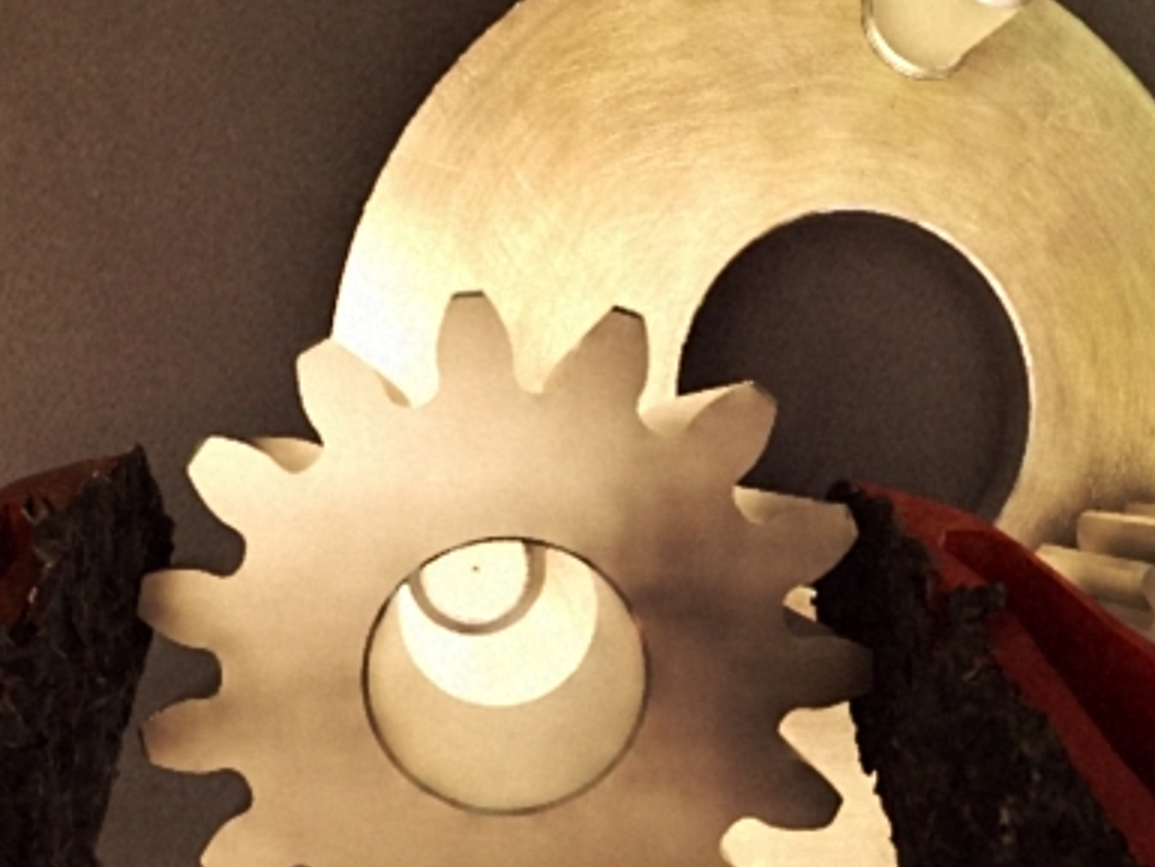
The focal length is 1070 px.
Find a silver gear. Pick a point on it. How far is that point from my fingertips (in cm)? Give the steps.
Where the fingertips would meet: at (503, 566), depth ≈ 7.2 cm
Silver gear: at (451, 775), depth ≈ 6.1 cm
Ahead = object depth - fingertip depth = 6.1 - 7.2 = -1.1 cm
Right of the fingertips ≈ -0.3 cm
Down from the fingertips ≈ 1.1 cm
Distance = √(ahead² + right² + down²) = √((-1.1)² + (-0.3)² + 1.1²) = 1.6 cm
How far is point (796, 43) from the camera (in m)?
0.133
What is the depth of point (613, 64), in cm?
13.3
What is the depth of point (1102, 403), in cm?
13.3
